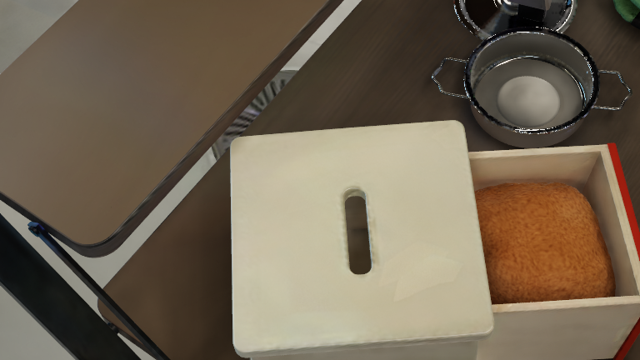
By my estimate, the silver pot at <543, 96> is 32.6 in from the camera.
The distance from the camera to point <518, 15> is 34.0 in.
Between point <273, 161> and point <363, 120>, the greater distance from the camera belongs to point <363, 120>.
The estimated distance from the silver pot at <543, 96> to point <363, 120> is 5.4 in.
The distance separating point <161, 292> and point <518, 15> is roughly 14.0 in.
Of the two, point <3, 29> and point <421, 132>, the farther is point <3, 29>.
The estimated distance from point <517, 152> to point <3, 29> is 53.4 in.
Point <517, 152> appears at a camera distance of 27.3 in.
